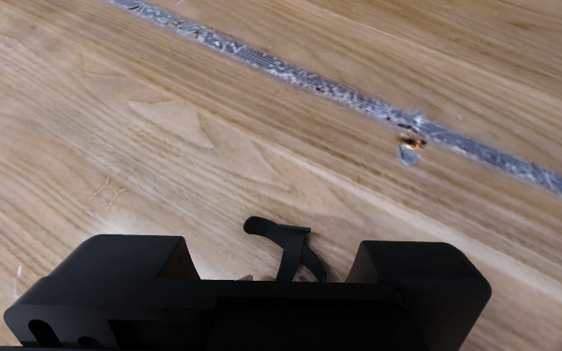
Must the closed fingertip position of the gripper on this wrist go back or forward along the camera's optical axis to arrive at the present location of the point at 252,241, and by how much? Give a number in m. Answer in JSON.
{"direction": "forward", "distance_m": 0.023}

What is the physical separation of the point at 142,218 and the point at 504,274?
10.01 inches

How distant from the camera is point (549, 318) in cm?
15.9

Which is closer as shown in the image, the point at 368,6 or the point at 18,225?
the point at 18,225

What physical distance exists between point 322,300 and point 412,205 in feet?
0.577

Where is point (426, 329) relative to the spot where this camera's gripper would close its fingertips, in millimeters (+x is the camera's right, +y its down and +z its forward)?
(31, -36, -106)

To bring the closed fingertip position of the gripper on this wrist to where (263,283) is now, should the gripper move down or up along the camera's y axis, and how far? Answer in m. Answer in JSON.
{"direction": "up", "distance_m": 0.048}

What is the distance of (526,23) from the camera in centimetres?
26.5

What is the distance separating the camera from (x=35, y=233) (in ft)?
0.588

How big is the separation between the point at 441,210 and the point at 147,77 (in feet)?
0.903

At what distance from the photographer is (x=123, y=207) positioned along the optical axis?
18.7 centimetres

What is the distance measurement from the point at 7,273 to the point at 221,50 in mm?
241

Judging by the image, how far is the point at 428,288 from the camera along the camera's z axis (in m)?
0.043

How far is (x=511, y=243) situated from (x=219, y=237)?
0.206 meters

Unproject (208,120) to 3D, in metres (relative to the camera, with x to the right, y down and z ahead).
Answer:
(-0.062, -0.047, 0.217)

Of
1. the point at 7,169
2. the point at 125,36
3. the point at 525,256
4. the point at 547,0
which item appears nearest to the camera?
the point at 525,256

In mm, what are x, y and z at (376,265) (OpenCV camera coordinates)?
(17, 16, 45)

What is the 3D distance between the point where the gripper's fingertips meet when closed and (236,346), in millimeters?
129

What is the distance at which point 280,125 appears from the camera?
215 mm

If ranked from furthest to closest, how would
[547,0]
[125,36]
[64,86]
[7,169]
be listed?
[547,0] → [125,36] → [64,86] → [7,169]

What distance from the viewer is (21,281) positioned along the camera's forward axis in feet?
0.549

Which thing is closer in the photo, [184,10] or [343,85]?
[343,85]

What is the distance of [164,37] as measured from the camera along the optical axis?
25.6 centimetres

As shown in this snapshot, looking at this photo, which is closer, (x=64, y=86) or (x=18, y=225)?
(x=18, y=225)

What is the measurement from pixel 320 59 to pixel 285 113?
0.073 metres

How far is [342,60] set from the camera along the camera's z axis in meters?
0.244

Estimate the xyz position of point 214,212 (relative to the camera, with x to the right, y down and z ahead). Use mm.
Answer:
(-49, 28, 185)
